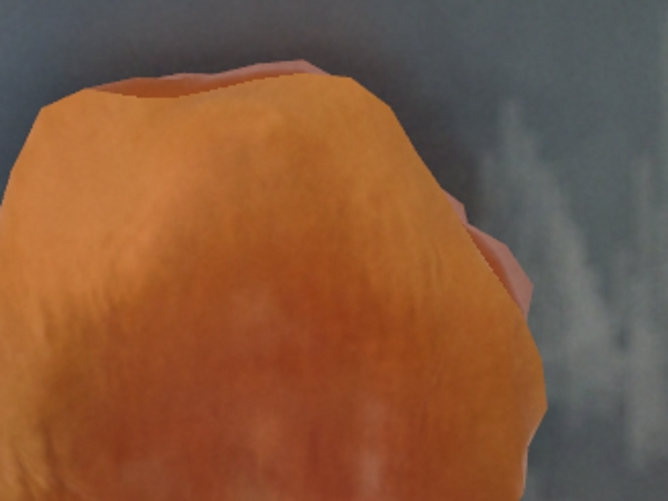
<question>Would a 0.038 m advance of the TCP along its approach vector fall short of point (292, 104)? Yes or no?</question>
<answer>No</answer>
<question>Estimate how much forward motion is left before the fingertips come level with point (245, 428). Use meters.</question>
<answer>I'd say 0.011 m.</answer>
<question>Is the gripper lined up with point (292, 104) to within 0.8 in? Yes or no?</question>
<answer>No</answer>
